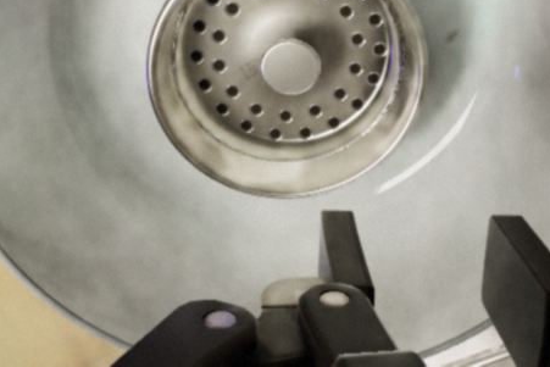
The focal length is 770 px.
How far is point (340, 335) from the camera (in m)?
0.111
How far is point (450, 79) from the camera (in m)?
0.254
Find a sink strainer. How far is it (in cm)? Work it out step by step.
Location: (315, 79)
Opposite edges: (146, 67), (428, 67)
Span in the image = 428 − 146 = 282 px
Real span ≈ 8.1 cm
Depth = focal length × real span / span in the image = 770 × 8.1 / 282 = 22.1 cm
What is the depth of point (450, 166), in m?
0.262
